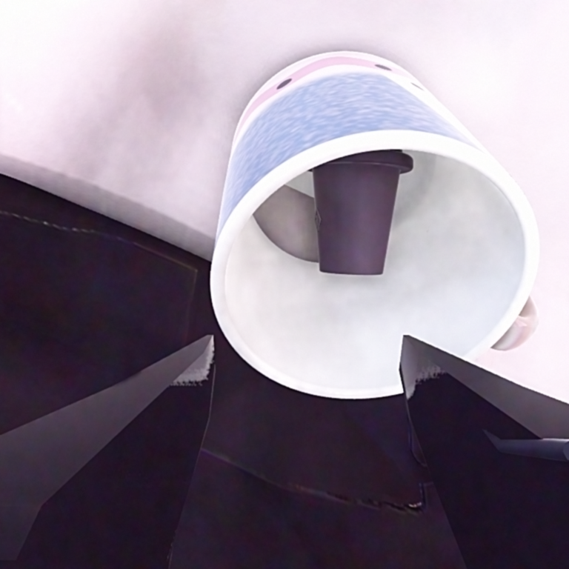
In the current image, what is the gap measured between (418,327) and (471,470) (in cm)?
8.6

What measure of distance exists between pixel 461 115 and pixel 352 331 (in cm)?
8.7

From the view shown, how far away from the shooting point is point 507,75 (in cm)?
18.7

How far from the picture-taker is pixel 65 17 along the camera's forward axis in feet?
0.52

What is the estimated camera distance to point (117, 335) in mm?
197

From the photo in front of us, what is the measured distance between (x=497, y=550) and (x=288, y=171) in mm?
81

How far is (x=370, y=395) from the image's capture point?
6.47 inches

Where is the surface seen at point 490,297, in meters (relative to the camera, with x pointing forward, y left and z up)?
(0.156, -0.059, -0.004)

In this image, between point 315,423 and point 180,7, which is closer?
point 180,7

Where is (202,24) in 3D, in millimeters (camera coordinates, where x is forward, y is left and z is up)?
(175, 26, 83)

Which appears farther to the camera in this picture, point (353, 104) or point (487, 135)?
point (487, 135)

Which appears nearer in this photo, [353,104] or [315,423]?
[353,104]

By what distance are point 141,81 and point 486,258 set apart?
0.12 metres

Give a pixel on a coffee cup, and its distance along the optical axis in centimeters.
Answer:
[346, 326], 18.5 centimeters

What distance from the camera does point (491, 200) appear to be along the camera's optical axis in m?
0.15

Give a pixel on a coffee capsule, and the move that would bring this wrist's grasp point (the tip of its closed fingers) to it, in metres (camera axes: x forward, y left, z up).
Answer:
(341, 201), offset (0.042, -0.013, 0.040)

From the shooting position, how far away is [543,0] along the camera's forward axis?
0.17 metres

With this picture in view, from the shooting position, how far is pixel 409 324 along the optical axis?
179mm

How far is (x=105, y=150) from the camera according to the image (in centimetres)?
18.1
